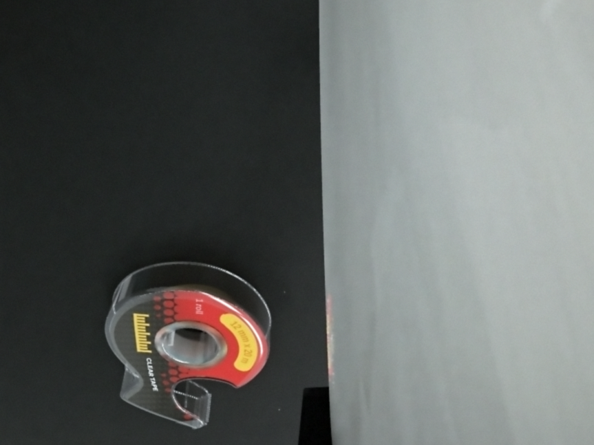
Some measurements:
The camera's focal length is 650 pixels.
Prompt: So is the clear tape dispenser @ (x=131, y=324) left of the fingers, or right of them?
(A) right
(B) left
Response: B

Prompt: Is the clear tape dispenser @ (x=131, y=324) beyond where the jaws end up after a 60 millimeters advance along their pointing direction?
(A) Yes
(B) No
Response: A

